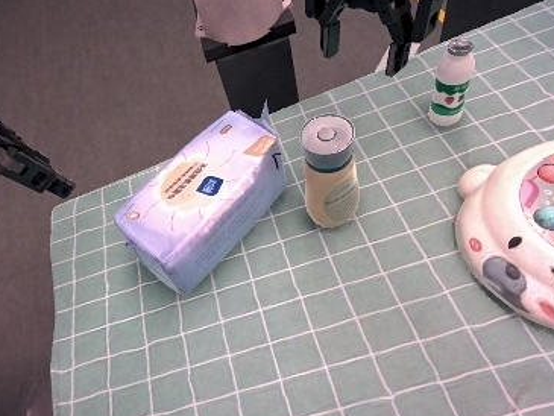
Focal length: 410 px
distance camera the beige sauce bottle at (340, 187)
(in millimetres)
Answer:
452 mm
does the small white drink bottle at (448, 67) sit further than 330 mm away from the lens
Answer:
yes
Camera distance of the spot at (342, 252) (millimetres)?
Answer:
498 mm
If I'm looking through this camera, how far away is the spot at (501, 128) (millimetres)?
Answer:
560 mm
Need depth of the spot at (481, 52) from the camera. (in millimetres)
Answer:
636 mm
